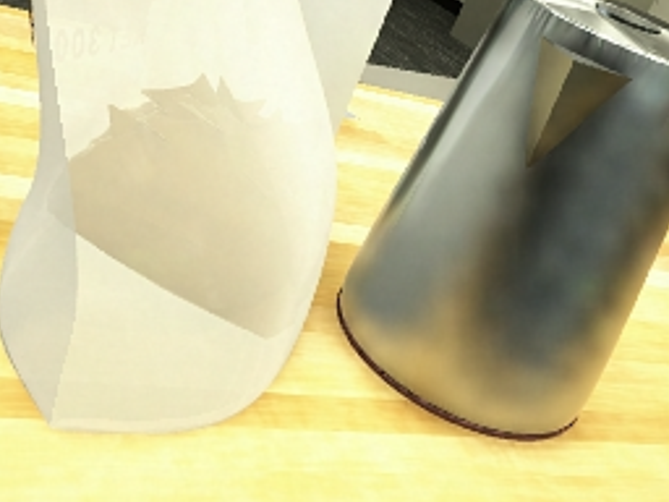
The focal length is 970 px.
<question>the silver metal pitcher broader than 10 inches
Return a boolean.</question>
<answer>false</answer>
